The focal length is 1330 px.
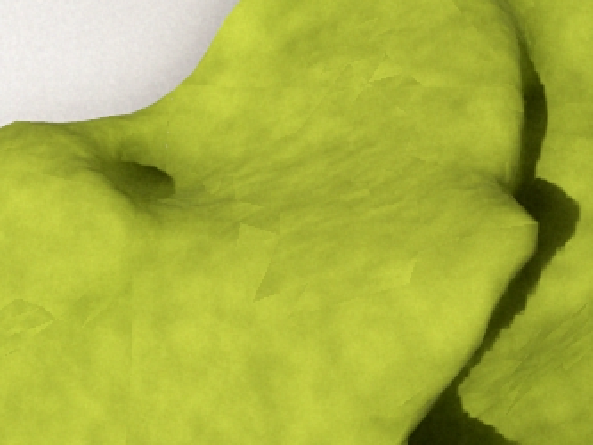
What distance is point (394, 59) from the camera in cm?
8.8

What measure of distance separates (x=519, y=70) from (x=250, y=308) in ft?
0.074

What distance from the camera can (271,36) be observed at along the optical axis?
0.096m

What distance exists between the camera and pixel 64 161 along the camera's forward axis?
88mm

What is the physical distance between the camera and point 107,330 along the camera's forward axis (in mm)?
86

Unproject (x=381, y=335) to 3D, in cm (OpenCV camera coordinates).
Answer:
(0.5, 0.6, 7.1)

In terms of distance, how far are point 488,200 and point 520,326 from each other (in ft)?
0.045

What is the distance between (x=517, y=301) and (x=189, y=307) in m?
0.020

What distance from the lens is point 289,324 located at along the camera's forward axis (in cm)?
7.6

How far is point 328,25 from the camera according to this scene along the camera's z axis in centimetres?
9.4

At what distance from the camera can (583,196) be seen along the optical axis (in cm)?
8.5

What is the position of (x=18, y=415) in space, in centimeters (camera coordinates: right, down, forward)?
(-1.9, 1.4, 9.3)

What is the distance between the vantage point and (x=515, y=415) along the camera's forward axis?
0.091 meters

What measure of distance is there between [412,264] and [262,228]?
0.044 feet

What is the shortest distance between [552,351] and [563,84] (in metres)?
0.018

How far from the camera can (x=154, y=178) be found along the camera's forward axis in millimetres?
94

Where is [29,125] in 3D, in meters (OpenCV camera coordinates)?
(-0.019, -0.007, 0.093)
